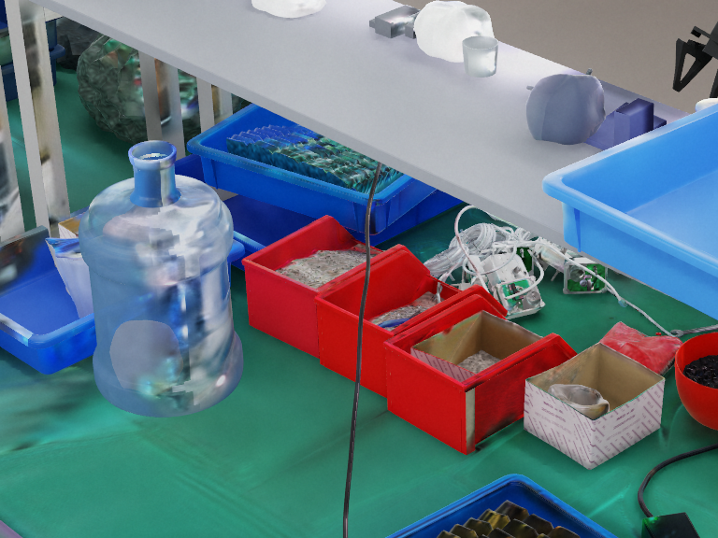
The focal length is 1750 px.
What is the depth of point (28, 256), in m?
2.735
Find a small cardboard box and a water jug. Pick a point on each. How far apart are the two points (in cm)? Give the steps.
Small cardboard box: pixel (631, 392), depth ≈ 242.8 cm
Water jug: pixel (158, 302), depth ≈ 233.9 cm
Gap across the image ≈ 65.4 cm
Depth gap = 242.8 - 233.9 = 8.9 cm
Total distance = √(gap across the image² + depth gap²) = √(65.4² + 8.9²) = 66.0 cm
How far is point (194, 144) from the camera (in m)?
2.831
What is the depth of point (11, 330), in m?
2.492
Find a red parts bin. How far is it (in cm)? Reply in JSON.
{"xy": [421, 400], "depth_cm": 237.7}
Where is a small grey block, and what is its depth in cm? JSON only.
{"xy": [394, 21], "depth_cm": 236.9}
